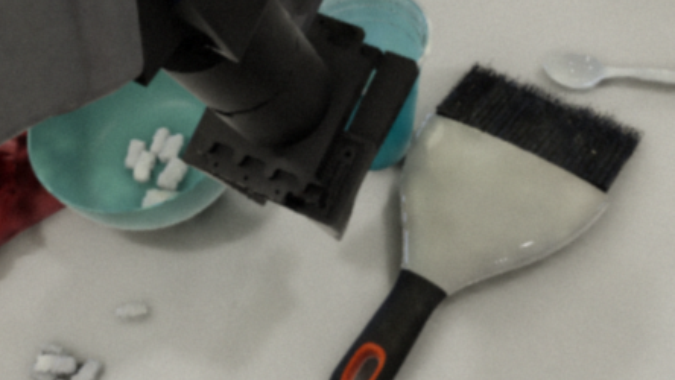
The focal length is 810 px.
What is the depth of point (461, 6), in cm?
68.2
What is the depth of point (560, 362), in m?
0.540
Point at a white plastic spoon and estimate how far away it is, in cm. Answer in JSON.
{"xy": [563, 69], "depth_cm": 63.3}
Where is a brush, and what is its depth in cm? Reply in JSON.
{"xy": [467, 177], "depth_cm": 57.3}
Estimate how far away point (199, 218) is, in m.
0.636
